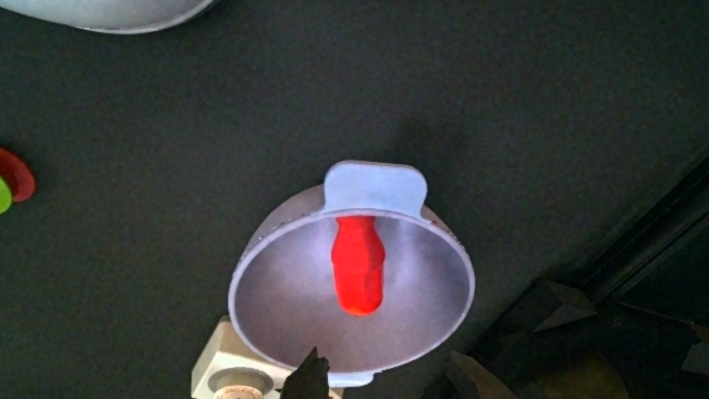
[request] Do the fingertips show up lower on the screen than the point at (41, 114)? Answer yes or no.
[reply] Yes
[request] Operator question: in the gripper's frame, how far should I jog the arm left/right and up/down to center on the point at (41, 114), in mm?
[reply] Left 157 mm and up 86 mm
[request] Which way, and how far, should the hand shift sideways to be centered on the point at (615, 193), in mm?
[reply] Right 154 mm
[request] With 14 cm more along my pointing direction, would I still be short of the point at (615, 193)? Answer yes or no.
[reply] No
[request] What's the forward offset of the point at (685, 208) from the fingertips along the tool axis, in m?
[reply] 0.083 m
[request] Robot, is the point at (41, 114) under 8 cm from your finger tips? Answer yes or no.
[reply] No
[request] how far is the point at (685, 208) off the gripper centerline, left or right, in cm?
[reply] Right 19.3 cm
